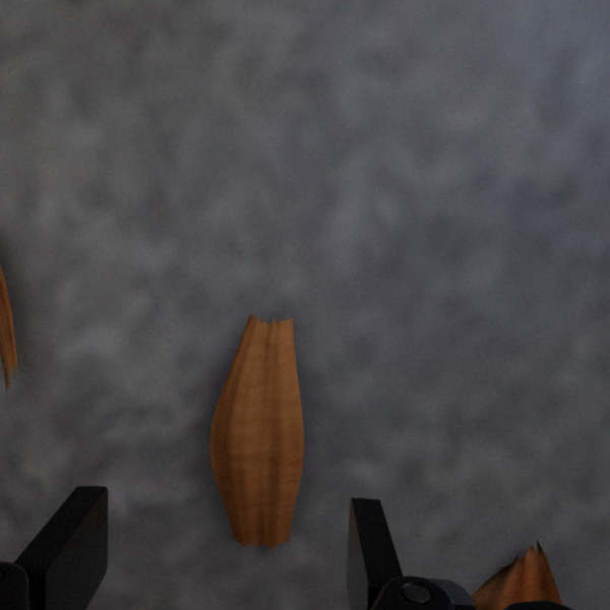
<question>What is the distance between the camera and the spot at column 258, row 514? Tell me briefly.</question>
<answer>About 20.3 cm.</answer>
<question>If you measured from the camera, would the spot at column 374, row 517 or the tan husk at column 252, row 413 be closer? Tell me briefly.</question>
<answer>The spot at column 374, row 517.</answer>
<question>If you measured straight from the spot at column 103, row 494 to the tan husk at column 252, row 413 with a ruler, what would you get? Tell me briefly.</question>
<answer>5.8 cm</answer>
<question>In the actual world, the spot at column 374, row 517 is how far from the spot at column 96, row 519? Answer in a sentence.</question>
<answer>My estimate is 6.1 cm.</answer>
<question>Estimate how far from the lens the spot at column 96, row 519 is. Tell me briefly.</question>
<answer>Approximately 14.3 cm.</answer>
